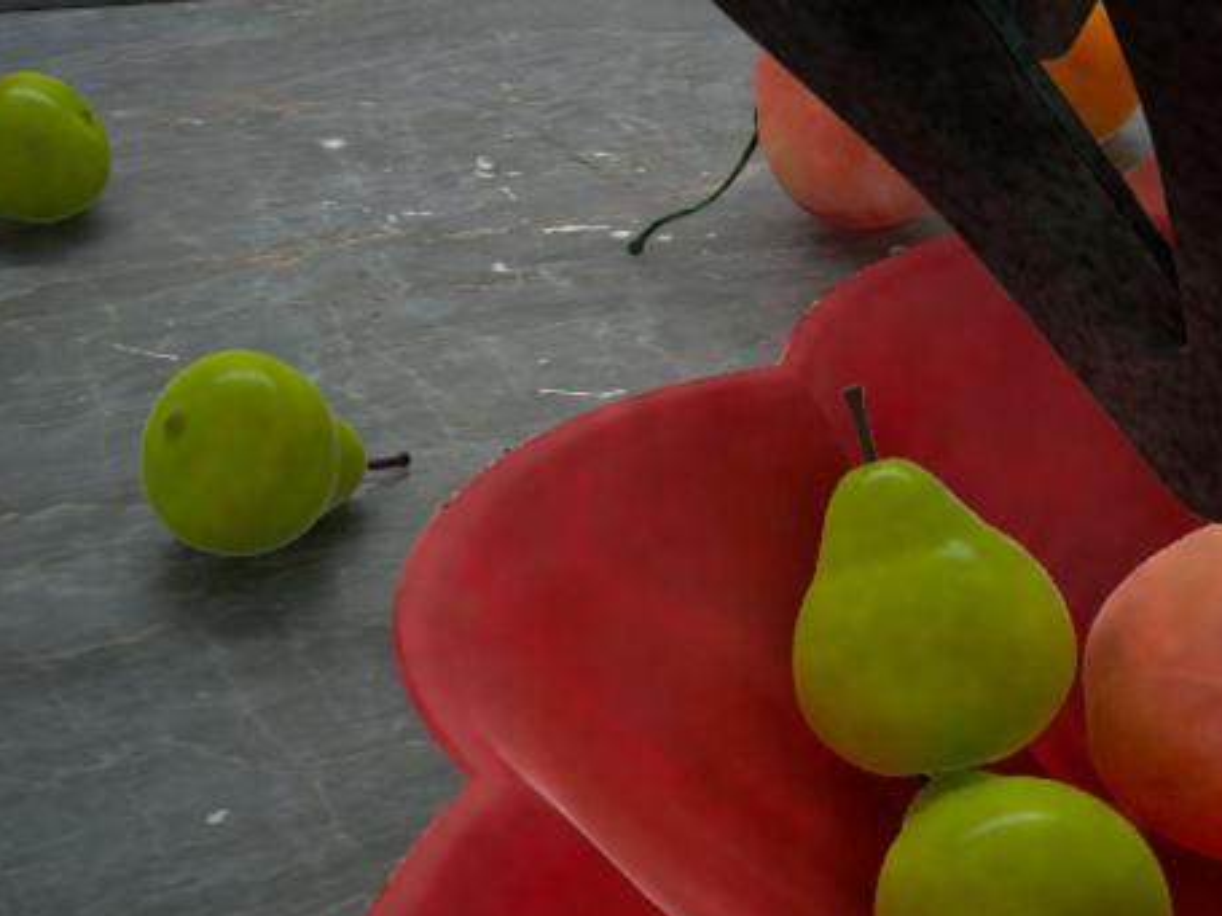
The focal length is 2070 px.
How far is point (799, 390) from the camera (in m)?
0.256
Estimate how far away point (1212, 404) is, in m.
0.158
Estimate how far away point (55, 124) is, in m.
0.420
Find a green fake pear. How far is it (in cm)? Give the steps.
Position in the image: (205, 444)
Endpoints: (158, 396), (319, 515)
Size in pixels = sqrt((319 - 158)**2 + (515 - 396)**2) = 200 px
Real size ~ 3.0 cm
Depth = focal length * real size / size in pixels = 2070 * 3.0 / 200 = 31.1 cm
